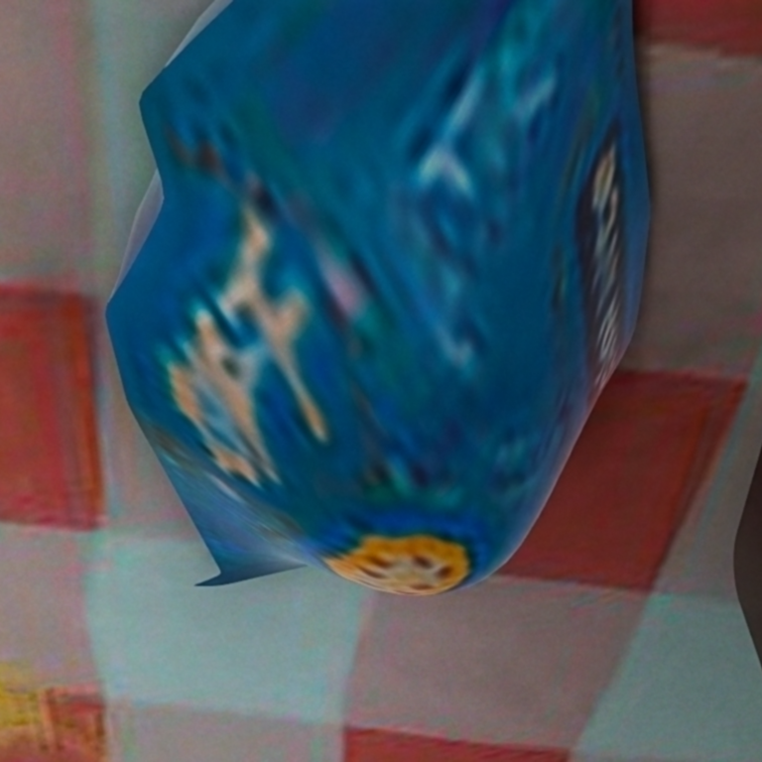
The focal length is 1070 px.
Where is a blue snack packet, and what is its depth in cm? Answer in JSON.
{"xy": [408, 385], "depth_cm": 10.3}
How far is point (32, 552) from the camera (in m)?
0.159
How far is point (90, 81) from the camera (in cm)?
11.4
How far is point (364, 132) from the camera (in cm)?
9.6
